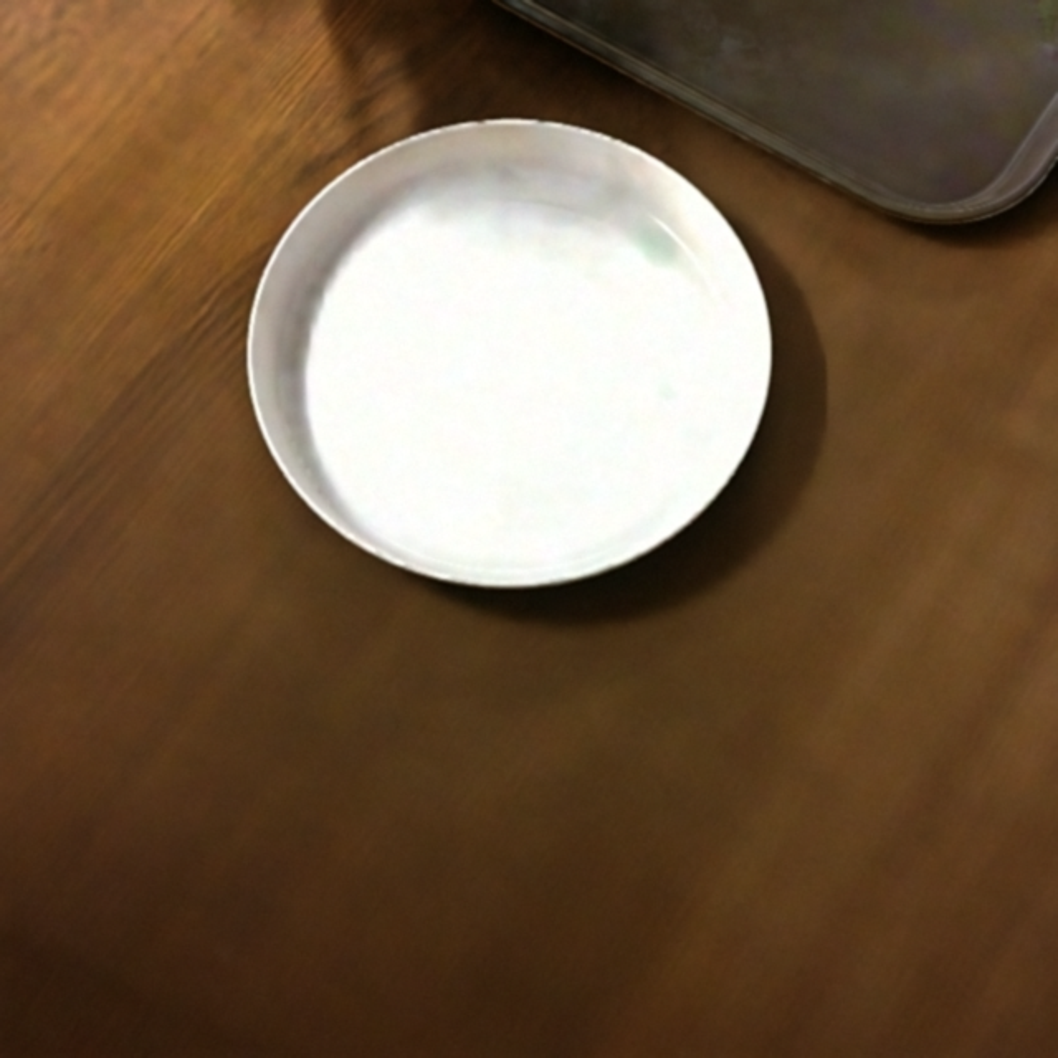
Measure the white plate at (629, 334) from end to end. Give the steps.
Physical size: about 18.6 cm
Edge pixels: (247, 354), (769, 354)
Size in the image = 769 - 247 = 522 px
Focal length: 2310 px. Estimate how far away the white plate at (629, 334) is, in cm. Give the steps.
Distance = focal length * physical size / size in the image = 2310 * 18.6 / 522 = 82.3 cm
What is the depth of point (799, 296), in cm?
84.6
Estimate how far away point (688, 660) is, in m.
0.79
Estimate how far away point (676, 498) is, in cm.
81.0
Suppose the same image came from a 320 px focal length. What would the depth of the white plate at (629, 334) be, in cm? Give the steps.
Distance = focal length * physical size / size in the image = 320 * 18.6 / 522 = 11.4 cm
